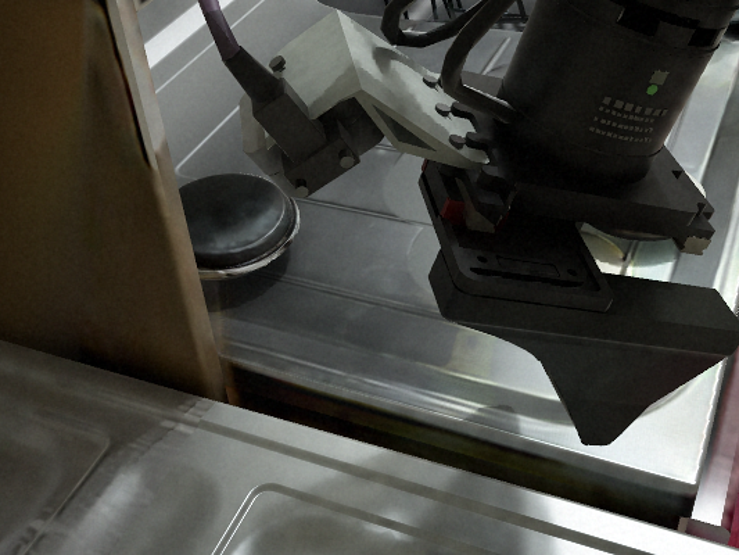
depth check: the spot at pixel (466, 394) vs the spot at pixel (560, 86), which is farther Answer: the spot at pixel (466, 394)
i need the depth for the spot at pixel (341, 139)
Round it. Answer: 27 centimeters
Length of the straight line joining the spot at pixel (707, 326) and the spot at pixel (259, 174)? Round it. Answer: 38 centimeters
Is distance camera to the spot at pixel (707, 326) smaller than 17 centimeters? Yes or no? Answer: no
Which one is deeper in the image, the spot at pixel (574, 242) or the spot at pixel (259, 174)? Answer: the spot at pixel (259, 174)
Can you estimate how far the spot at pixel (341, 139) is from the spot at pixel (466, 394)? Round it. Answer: 20 centimeters
